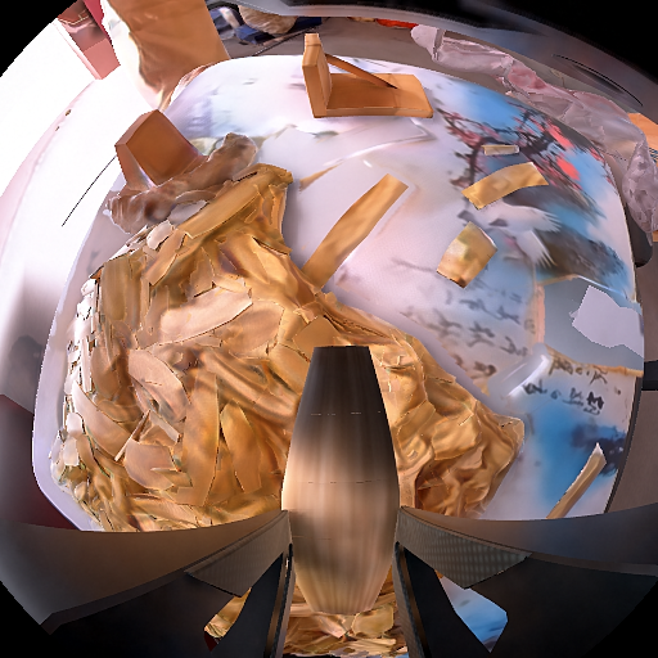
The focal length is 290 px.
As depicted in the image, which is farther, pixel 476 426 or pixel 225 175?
pixel 225 175

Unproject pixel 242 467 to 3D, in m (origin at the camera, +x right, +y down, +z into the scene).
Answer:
(-0.037, 0.059, 0.108)

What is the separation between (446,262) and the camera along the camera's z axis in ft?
0.58

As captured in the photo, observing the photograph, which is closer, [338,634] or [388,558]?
[388,558]

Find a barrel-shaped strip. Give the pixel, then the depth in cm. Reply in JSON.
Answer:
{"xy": [342, 564], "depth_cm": 6.3}

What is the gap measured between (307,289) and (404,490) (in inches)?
5.01

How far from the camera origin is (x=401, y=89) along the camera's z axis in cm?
19.9

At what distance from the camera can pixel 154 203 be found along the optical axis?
0.19 meters

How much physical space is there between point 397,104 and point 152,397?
0.30 metres

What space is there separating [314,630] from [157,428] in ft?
0.56

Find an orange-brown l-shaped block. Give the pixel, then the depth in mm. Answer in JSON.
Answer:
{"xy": [318, 79], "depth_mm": 165}

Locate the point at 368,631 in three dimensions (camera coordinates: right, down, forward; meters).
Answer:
(0.025, 0.193, 0.107)

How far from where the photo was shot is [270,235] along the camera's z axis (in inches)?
7.07

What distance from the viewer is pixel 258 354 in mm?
139

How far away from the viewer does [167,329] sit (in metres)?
0.15

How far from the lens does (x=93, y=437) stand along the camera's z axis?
0.14 meters

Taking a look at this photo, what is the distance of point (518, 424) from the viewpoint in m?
0.15

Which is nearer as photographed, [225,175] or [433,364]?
[433,364]

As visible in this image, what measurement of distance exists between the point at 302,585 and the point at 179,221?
22.3 centimetres
